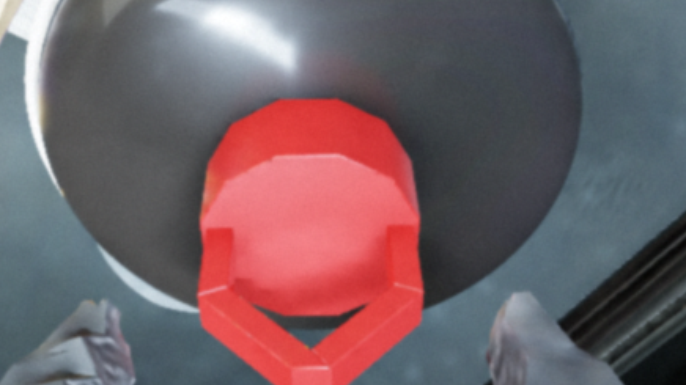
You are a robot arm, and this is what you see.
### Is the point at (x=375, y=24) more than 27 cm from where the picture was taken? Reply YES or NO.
NO

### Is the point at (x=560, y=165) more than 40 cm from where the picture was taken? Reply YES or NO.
NO

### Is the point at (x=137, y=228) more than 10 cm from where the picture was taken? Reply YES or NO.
YES

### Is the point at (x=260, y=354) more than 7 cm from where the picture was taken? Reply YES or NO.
YES

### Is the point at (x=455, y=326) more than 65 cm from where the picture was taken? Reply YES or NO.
NO

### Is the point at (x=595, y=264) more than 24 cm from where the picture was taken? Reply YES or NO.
YES

